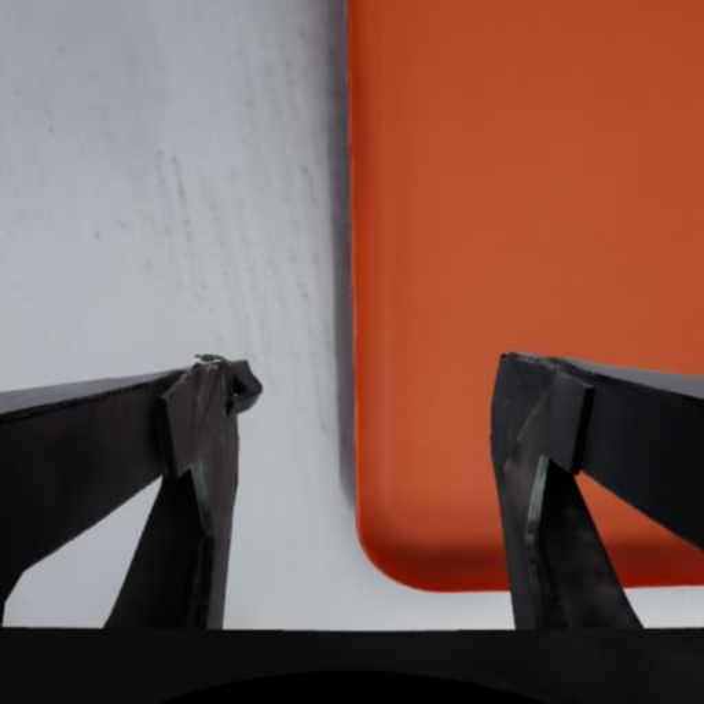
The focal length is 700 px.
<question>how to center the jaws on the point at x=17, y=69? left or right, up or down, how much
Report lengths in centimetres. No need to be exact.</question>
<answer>left by 7 cm, up by 4 cm</answer>
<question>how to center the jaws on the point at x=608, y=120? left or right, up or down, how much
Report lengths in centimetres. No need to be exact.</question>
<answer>right by 5 cm, up by 3 cm</answer>
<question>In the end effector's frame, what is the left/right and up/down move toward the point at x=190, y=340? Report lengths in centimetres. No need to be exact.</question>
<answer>left by 4 cm, down by 2 cm</answer>
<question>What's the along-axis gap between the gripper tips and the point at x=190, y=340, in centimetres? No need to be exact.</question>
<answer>7 cm</answer>
